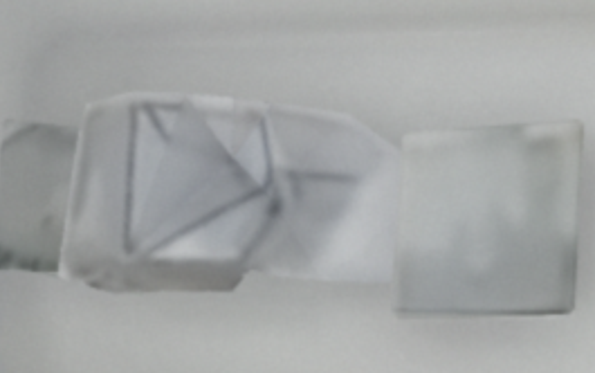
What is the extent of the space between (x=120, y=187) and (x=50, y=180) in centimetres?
1.4

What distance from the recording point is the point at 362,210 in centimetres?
10.9

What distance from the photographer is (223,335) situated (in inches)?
4.53

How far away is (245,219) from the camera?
0.105 m

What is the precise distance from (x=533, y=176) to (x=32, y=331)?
0.076m

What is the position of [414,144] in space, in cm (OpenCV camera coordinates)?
(1.3, -0.5, 9.9)

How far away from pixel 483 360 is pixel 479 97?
1.36 inches

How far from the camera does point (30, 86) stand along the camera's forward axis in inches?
5.08

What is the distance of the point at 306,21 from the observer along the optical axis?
0.120 metres

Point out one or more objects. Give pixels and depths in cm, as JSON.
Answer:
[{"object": "small whitish cube", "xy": [456, 192], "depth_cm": 9.6}]

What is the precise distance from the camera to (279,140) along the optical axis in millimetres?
106

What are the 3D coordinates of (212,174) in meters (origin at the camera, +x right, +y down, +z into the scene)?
(-0.012, -0.002, 0.109)

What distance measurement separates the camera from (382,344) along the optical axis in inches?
4.35

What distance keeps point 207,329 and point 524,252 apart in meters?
0.046

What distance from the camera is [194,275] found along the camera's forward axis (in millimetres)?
99
